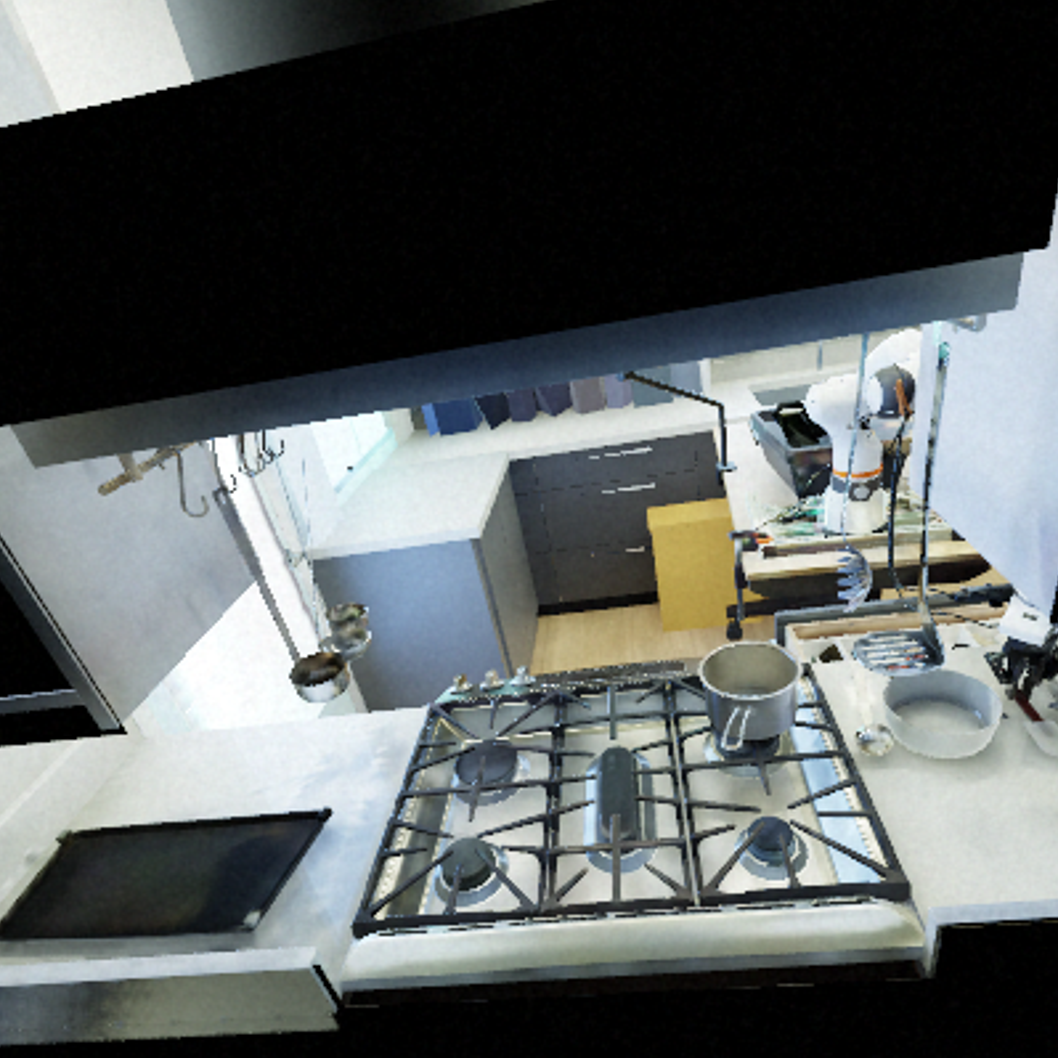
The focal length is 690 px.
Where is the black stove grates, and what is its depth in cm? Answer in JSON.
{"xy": [900, 892], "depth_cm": 89.0}
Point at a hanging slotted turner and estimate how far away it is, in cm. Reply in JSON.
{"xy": [932, 632], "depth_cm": 70.6}
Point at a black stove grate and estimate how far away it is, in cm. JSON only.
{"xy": [611, 905], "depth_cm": 93.5}
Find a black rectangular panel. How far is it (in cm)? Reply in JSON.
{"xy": [245, 871], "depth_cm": 114.0}
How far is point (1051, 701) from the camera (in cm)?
118.6
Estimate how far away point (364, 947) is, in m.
0.914
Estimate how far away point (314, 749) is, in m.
1.416
